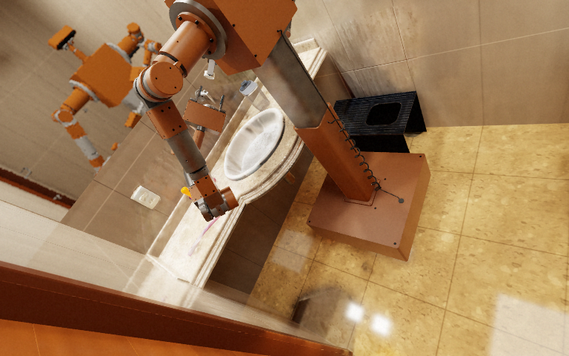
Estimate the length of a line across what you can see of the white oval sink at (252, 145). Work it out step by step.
Real span ~ 44.7 cm
Edges: (224, 174), (283, 115)
Span in pixels = sqrt((283 - 224)**2 + (174 - 115)**2) = 83 px
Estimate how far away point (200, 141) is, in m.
1.056
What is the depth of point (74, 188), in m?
1.077
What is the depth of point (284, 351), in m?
0.906
